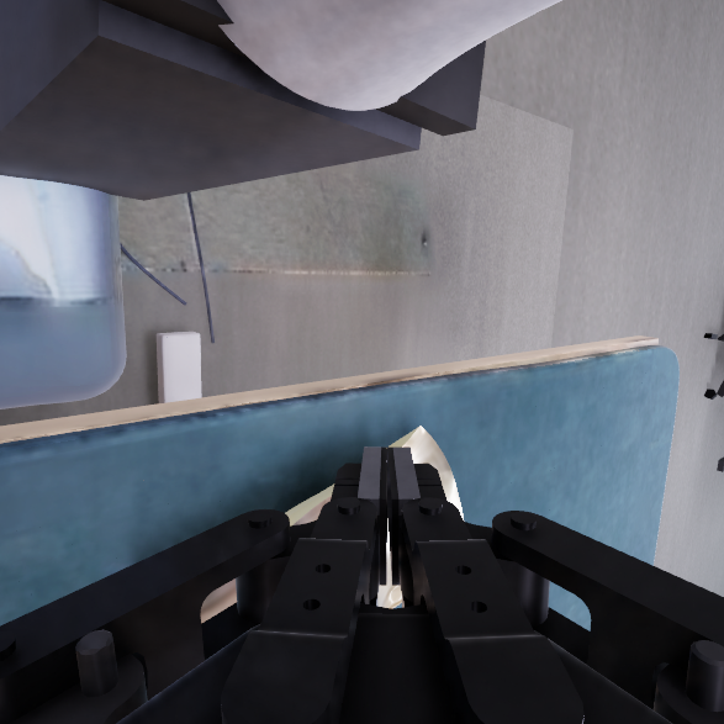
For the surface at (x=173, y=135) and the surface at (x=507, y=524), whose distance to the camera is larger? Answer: the surface at (x=173, y=135)
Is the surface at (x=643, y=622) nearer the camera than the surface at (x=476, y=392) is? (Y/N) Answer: Y
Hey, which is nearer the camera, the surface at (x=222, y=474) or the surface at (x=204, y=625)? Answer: the surface at (x=204, y=625)
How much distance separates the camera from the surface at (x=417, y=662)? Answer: ~2.9 inches
